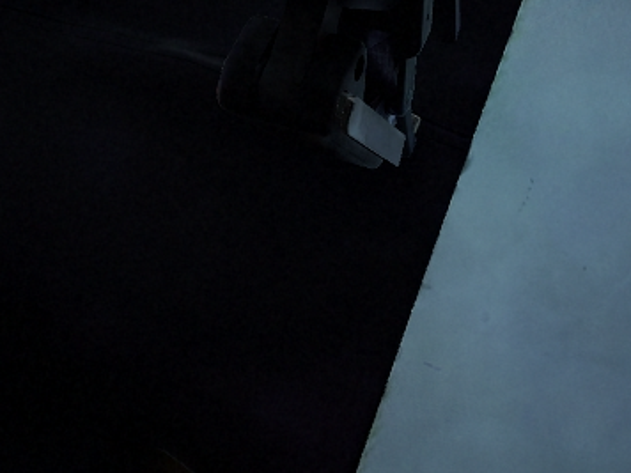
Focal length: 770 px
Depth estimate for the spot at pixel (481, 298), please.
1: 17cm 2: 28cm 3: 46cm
2
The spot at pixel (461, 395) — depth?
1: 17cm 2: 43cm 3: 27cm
3
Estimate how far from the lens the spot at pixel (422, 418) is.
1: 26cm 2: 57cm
1
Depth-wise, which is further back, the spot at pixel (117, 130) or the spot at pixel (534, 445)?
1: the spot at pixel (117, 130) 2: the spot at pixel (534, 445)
1
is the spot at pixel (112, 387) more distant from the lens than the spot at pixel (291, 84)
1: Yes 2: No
1
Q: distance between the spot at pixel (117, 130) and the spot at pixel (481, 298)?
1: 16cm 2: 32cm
1
